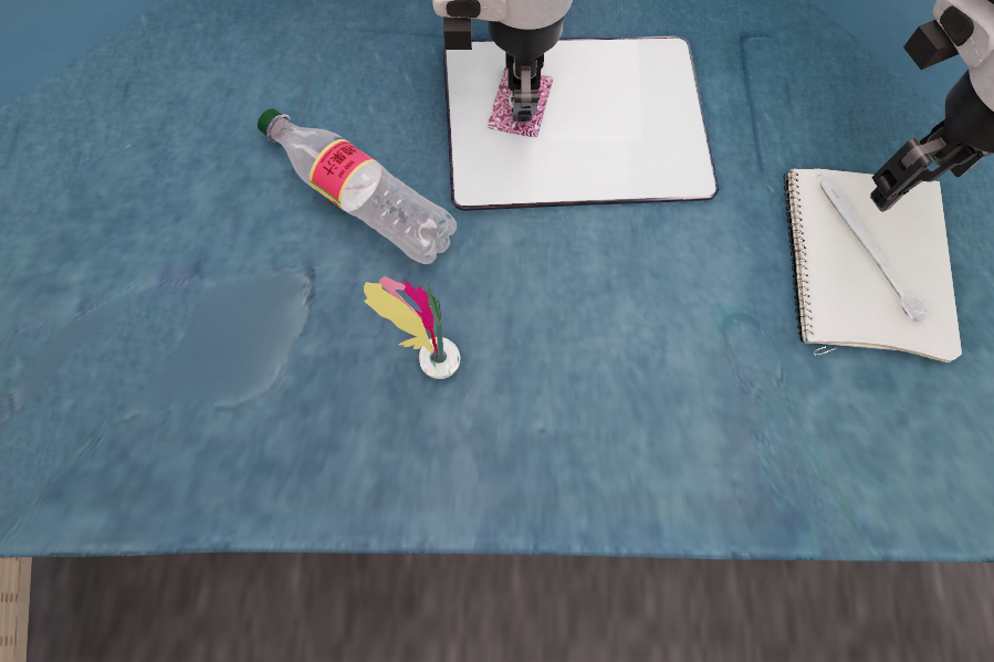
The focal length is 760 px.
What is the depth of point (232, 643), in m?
1.332
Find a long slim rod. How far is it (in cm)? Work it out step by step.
Pixel: (914, 303)
Edges: (820, 182), (923, 319)
Span in the image = sqrt((923 - 820)**2 + (319 - 182)**2) = 171 px
True span ~ 18.5 cm
Distance = focal length * true span / span in the image = 760 * 18.5 / 171 = 82.2 cm
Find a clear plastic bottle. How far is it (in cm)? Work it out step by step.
Pixel: (416, 212)
Edges: (269, 122), (447, 247)
Span in the image = sqrt((447 - 269)**2 + (247 - 122)**2) = 218 px
True span ~ 23.4 cm
Distance = focal length * true span / span in the image = 760 * 23.4 / 218 = 81.6 cm
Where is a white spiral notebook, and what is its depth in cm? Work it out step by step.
Pixel: (828, 283)
Edges: (793, 272), (949, 258)
Span in the image = sqrt((949 - 793)**2 + (272 - 258)**2) = 157 px
True span ~ 17.6 cm
Distance = focal length * true span / span in the image = 760 * 17.6 / 157 = 85.2 cm
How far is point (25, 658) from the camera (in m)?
1.258
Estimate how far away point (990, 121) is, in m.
0.595
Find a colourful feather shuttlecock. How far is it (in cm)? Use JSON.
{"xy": [440, 366], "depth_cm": 75.7}
